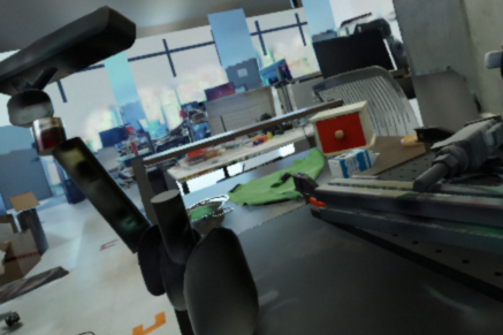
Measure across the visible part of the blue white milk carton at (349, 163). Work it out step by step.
True size: about 10.3 cm
Edges: (331, 171), (376, 153)
Size in pixels = sqrt((376 - 331)^2 + (171 - 153)^2) = 48 px
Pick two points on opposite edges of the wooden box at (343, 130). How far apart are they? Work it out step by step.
True size: about 15.3 cm
Edges: (315, 137), (370, 124)
Size in pixels = sqrt((370 - 315)^2 + (137 - 124)^2) = 57 px
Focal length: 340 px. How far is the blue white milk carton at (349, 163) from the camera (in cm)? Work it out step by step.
Depth = focal length * true size / size in pixels = 340 * 10.3 / 48 = 73.0 cm
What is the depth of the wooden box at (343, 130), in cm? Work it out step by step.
Depth = focal length * true size / size in pixels = 340 * 15.3 / 57 = 91.3 cm
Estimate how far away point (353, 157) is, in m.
0.679
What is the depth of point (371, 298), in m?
0.261
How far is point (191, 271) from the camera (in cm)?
24.7
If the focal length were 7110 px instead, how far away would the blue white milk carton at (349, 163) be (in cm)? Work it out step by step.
Depth = focal length * true size / size in pixels = 7110 * 10.3 / 48 = 1525.7 cm
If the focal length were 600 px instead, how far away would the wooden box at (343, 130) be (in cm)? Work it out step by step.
Depth = focal length * true size / size in pixels = 600 * 15.3 / 57 = 161.1 cm
